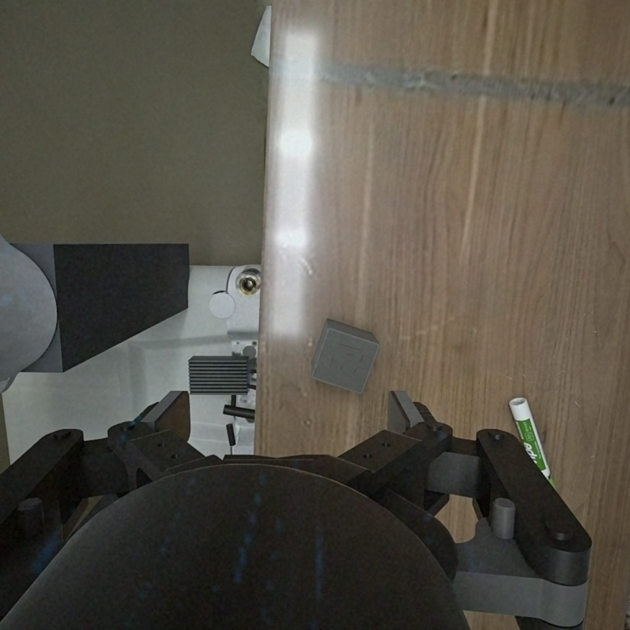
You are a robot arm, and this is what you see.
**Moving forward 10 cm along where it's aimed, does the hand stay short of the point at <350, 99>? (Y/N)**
Y

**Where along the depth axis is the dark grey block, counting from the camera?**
42.7 cm

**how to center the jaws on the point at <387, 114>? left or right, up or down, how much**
8.4 cm to the right; 20.1 cm up

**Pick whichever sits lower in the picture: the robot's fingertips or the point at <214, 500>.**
the point at <214, 500>

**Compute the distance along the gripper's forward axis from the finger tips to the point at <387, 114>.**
28.2 cm

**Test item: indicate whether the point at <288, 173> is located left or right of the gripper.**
left

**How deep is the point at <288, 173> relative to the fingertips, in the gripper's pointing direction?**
28.2 cm

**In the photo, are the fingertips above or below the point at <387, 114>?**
below

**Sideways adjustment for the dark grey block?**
4.0 cm to the right

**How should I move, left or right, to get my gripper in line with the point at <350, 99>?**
right

